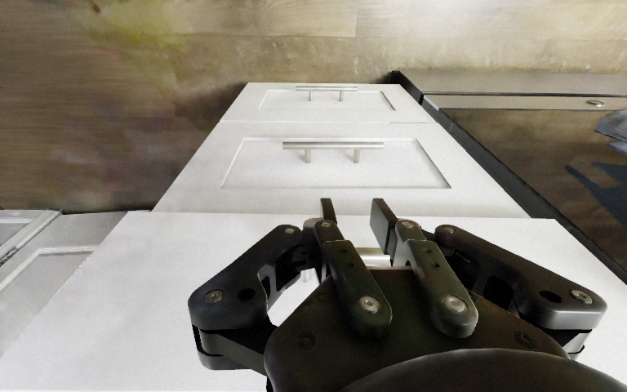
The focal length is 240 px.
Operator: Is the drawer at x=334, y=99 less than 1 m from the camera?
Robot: yes
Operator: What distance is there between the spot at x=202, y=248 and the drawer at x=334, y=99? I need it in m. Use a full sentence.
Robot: The drawer at x=334, y=99 lies at a distance from the spot at x=202, y=248 of about 0.528 m.
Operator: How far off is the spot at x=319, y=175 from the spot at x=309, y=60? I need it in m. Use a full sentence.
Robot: Taking depth into account, the spot at x=309, y=60 and the spot at x=319, y=175 are 0.592 m apart.
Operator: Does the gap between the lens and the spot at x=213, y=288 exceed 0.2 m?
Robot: no
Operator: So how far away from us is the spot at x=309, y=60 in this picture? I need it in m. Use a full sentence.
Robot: The distance from the camera to the spot at x=309, y=60 is 0.784 m.
